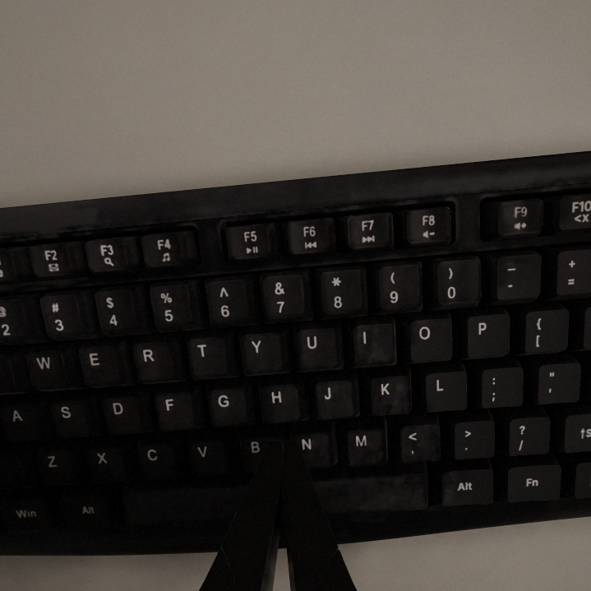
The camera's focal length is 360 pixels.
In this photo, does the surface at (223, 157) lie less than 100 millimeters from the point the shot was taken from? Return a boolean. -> false
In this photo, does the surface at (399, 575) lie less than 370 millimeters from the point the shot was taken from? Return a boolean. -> true
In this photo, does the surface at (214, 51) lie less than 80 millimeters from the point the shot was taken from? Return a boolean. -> false
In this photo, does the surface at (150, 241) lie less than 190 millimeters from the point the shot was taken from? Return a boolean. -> true
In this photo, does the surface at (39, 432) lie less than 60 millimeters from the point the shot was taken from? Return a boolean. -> false
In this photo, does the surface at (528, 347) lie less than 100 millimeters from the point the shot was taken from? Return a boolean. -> false
